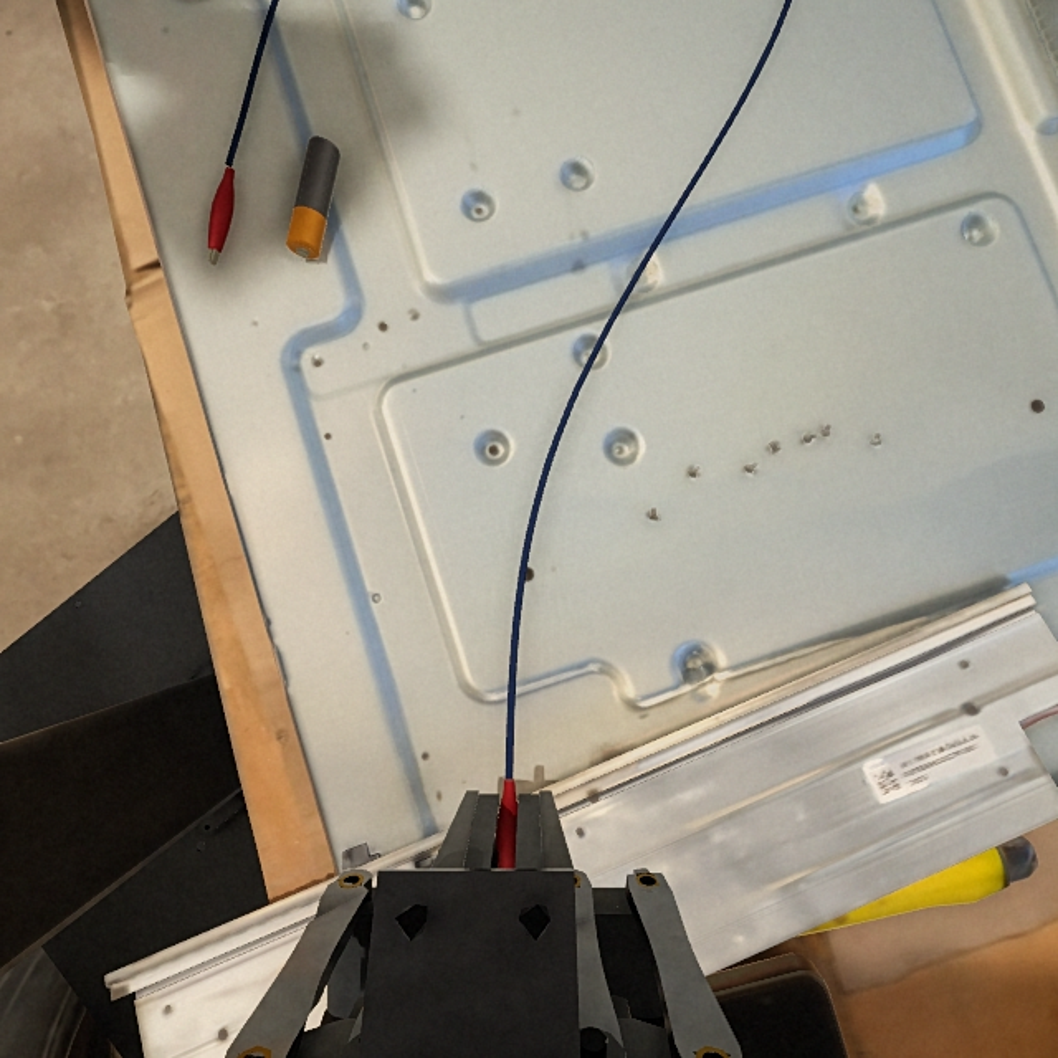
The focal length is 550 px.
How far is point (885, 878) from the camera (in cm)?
20.9
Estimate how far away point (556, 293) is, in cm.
24.8
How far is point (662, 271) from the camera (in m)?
0.25
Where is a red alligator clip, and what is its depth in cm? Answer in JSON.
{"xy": [217, 230], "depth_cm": 24.0}
